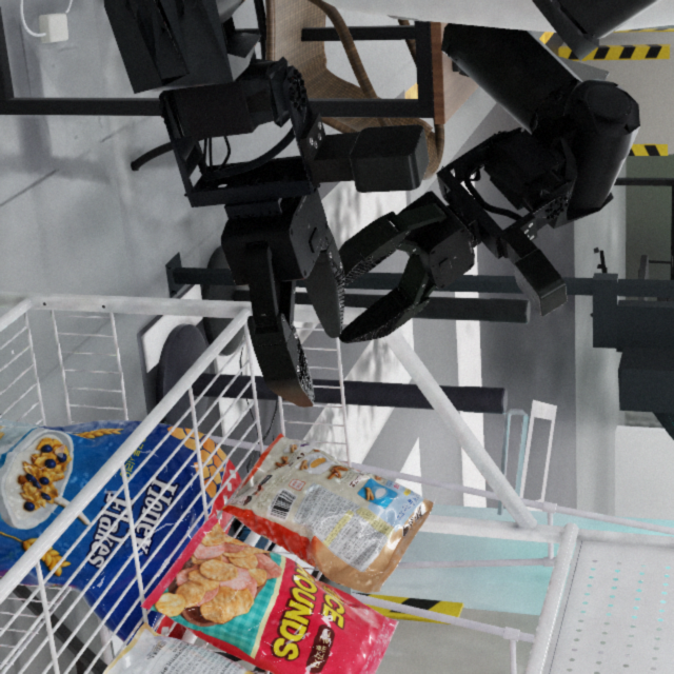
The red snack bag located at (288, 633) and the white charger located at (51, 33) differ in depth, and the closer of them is the red snack bag.
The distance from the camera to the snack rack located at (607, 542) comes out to 5.0 feet.
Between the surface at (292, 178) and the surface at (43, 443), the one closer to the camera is the surface at (292, 178).
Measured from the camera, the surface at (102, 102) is 8.8 feet away.
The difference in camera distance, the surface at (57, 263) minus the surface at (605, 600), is 5.2 feet.
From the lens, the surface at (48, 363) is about 9.8 feet away.
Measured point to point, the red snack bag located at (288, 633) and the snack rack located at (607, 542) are 1.3 feet apart.
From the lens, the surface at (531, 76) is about 4.6 feet away.
